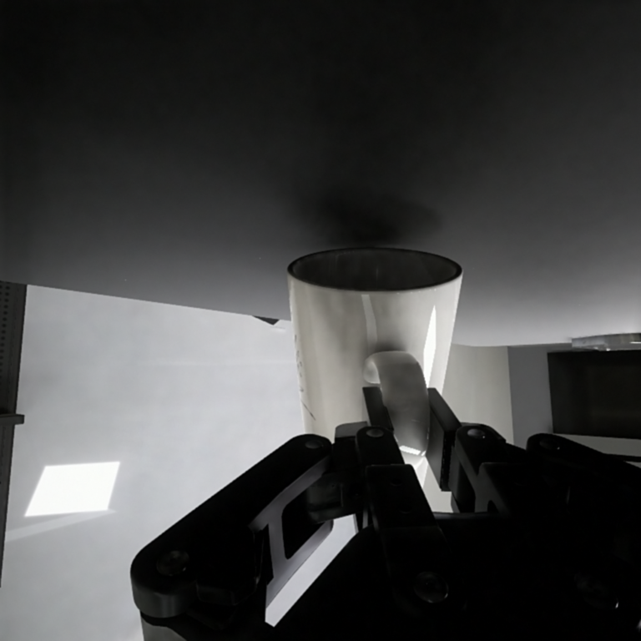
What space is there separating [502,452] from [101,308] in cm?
80.9

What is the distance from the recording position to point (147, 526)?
2.661 feet

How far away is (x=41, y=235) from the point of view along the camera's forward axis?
0.726 ft

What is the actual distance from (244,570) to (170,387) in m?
0.86

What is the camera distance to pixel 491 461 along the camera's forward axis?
10.7 cm

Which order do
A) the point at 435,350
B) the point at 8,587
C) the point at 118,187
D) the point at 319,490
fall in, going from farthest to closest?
the point at 8,587
the point at 435,350
the point at 118,187
the point at 319,490

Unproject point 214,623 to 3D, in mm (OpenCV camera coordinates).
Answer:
(-18, 52, 71)

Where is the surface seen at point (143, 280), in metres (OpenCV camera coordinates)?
(-0.139, -0.032, 0.325)

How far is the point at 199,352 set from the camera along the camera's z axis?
943 millimetres

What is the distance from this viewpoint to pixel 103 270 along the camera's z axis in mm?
294

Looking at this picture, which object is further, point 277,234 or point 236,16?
point 277,234

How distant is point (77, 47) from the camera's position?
95 mm

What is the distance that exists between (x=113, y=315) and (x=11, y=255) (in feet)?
1.88

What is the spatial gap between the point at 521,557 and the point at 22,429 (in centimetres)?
78.6

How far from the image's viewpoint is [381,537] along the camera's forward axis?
77 millimetres

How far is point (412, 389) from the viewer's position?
14.7 cm

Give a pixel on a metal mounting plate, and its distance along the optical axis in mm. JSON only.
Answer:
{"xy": [615, 340], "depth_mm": 804}

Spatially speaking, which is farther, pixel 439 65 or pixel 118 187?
pixel 118 187
